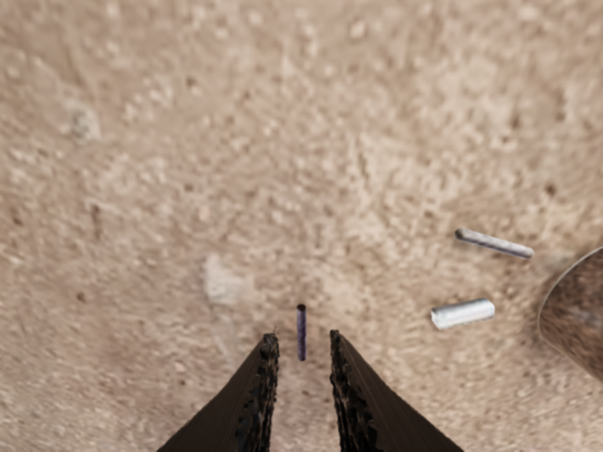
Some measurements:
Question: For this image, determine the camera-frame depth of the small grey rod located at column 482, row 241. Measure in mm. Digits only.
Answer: 84

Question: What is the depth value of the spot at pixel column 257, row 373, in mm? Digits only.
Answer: 62

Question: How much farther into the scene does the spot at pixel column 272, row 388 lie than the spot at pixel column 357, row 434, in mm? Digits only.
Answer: 26

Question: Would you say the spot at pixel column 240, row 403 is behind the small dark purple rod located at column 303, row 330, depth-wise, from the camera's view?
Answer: no

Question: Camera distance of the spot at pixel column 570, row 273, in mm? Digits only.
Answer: 89

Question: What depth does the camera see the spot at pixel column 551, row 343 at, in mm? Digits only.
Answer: 99

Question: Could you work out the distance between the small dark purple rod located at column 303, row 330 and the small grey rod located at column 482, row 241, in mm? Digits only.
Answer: 77

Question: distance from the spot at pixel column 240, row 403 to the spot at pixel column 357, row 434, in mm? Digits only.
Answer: 27

